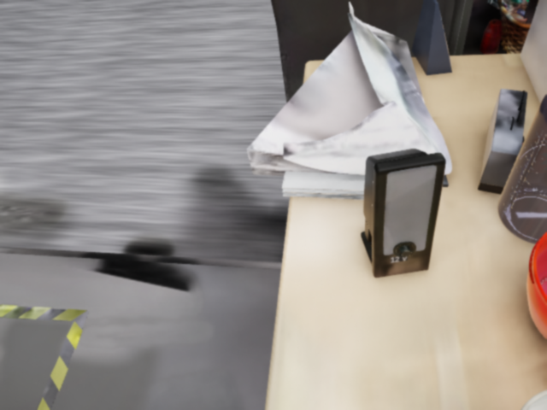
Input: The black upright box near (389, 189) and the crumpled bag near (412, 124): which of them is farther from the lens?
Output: the crumpled bag
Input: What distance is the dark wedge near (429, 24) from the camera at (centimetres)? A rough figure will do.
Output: about 69 centimeters
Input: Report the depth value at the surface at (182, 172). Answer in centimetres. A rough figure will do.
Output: about 207 centimeters
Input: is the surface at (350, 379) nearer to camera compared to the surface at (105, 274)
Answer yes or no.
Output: yes
